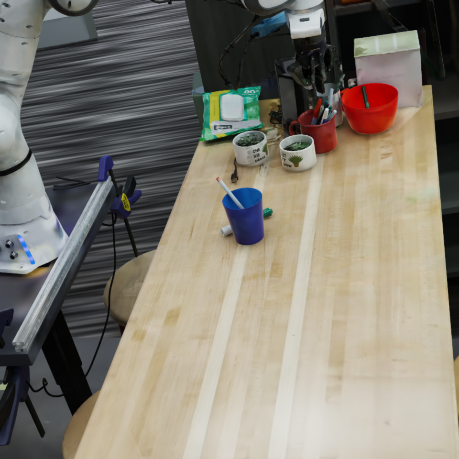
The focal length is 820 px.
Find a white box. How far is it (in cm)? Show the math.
Pixel: (390, 50)
Edges: (356, 75), (421, 67)
Size in pixels = sqrt((421 - 356)^2 + (75 - 67)^2) = 65 px
True size ≈ 15.7 cm
Depth = focal length * true size / size in pixels = 820 * 15.7 / 65 = 198.1 cm
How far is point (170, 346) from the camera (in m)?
1.455
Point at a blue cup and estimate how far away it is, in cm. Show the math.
Pixel: (241, 228)
Edges: (241, 188), (245, 245)
Size in pixels = sqrt((245 - 241)^2 + (245 - 188)^2) = 57 px
True size ≈ 11.8 cm
Depth = focal length * true size / size in pixels = 820 * 11.8 / 57 = 169.8 cm
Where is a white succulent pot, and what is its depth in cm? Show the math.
Pixel: (252, 146)
Edges: (234, 151), (267, 145)
Size in pixels = sqrt((267 - 234)^2 + (151 - 145)^2) = 34 px
True size ≈ 8.0 cm
Depth = focal length * true size / size in pixels = 820 * 8.0 / 34 = 192.9 cm
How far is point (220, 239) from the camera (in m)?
1.710
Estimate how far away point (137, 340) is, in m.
1.484
